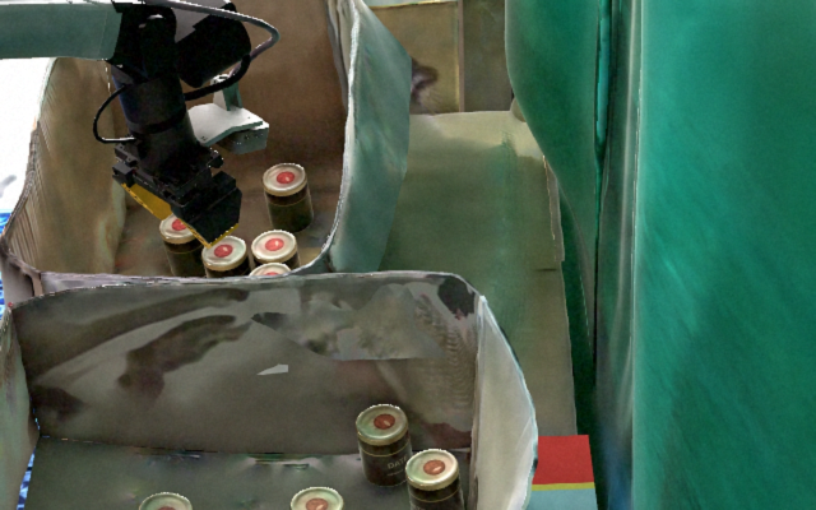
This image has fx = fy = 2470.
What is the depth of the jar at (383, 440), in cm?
228.9
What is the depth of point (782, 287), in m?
1.520
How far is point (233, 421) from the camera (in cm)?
232.2
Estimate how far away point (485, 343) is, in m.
2.214
